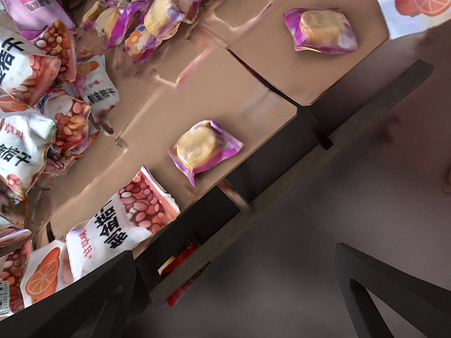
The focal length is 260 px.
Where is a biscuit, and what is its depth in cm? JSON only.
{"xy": [185, 154], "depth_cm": 23.2}
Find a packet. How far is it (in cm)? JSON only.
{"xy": [75, 128], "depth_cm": 29.0}
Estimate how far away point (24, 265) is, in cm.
28.4
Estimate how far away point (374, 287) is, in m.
0.086
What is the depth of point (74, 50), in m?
0.301
